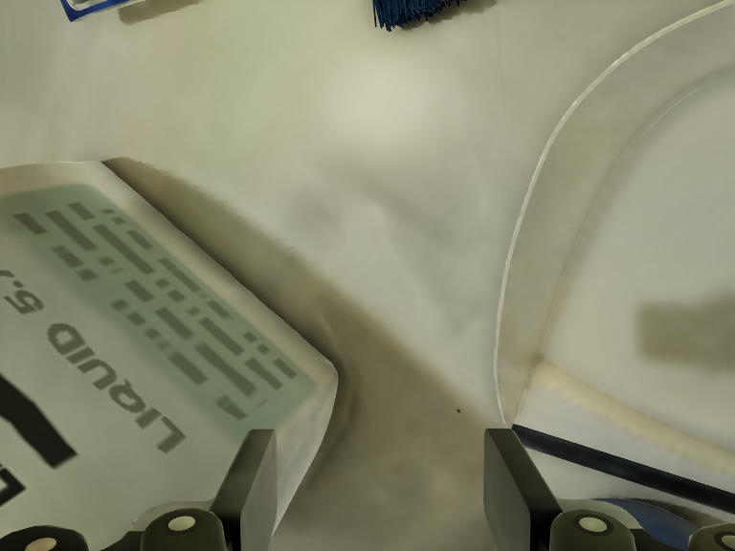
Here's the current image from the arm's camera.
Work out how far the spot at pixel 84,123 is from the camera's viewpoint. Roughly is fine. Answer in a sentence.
In camera coordinates, the spot at pixel 84,123 has a depth of 13 inches.

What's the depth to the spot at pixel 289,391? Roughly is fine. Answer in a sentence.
The estimated depth of the spot at pixel 289,391 from the camera is 11 inches.

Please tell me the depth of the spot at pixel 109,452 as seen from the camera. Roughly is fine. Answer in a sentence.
The depth of the spot at pixel 109,452 is 8 inches.

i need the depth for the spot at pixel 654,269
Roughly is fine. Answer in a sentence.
From where the picture was taken, the spot at pixel 654,269 is about 9 inches away.

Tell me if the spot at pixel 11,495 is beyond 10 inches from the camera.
nope

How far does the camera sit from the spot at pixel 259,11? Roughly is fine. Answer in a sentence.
The camera is separated from the spot at pixel 259,11 by 11 inches.

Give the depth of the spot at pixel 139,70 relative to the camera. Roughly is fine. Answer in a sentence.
The z-distance from the camera to the spot at pixel 139,70 is 12 inches.

